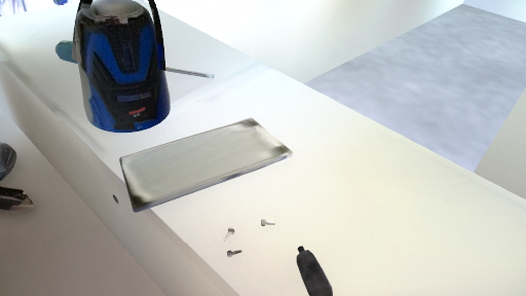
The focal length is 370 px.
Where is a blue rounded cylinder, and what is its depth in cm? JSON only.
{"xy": [129, 37], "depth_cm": 36.6}
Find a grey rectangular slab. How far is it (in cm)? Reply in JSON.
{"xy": [195, 168], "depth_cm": 37.3}
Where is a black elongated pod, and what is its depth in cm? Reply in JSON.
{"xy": [308, 262], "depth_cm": 29.1}
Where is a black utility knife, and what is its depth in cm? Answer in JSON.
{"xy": [17, 199], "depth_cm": 50.5}
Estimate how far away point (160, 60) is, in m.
0.394
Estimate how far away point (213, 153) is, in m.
0.392
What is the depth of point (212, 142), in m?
0.407
